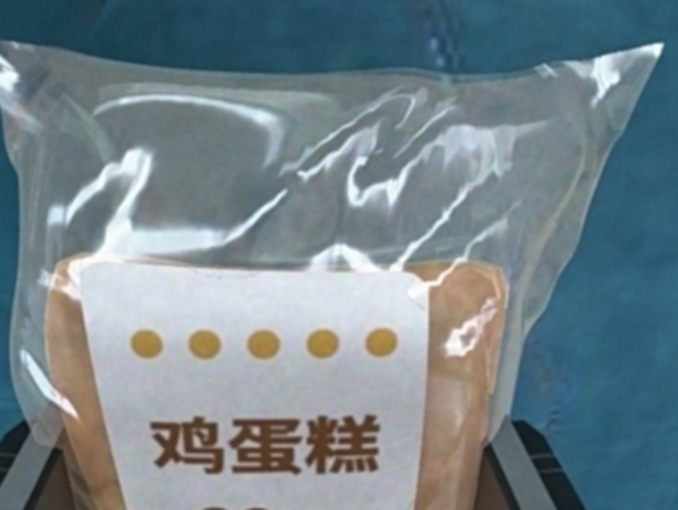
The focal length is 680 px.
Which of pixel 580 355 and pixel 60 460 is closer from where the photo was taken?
pixel 60 460

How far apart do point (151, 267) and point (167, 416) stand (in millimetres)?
22

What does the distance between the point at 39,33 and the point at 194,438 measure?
18.7 cm

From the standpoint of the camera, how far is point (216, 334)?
0.09 meters

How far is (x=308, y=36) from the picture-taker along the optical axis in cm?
22.8

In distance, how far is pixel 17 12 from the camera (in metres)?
0.22

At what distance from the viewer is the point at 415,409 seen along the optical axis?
0.09m

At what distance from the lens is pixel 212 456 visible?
0.09m

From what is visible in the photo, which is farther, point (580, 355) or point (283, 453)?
point (580, 355)

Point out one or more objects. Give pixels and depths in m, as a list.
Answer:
- wrapped pastry [333,249]: 0.087 m

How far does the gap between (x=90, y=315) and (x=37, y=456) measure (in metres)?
0.03

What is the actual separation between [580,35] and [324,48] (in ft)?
0.32

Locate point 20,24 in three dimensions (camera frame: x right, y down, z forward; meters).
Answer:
(-0.115, -0.083, 0.218)

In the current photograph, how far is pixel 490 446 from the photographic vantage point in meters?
0.10

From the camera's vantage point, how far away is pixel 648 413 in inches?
11.76

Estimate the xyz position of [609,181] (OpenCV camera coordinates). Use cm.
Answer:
(10.8, -2.8, 25.5)

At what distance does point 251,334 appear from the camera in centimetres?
8.8
